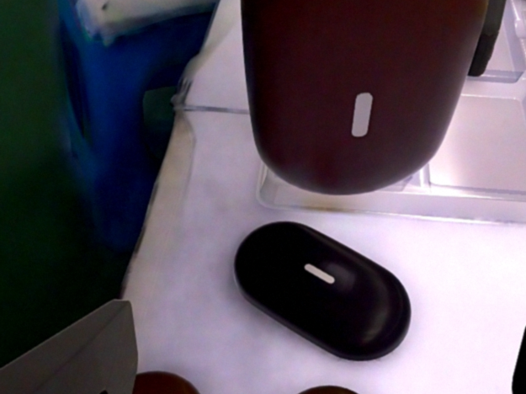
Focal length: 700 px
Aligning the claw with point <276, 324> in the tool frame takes 2.6 cm to the left and 12.0 cm down.
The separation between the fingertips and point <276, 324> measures 18.8 cm.
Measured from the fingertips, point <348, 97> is 4.7 cm away.
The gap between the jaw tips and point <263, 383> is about 17.4 cm.
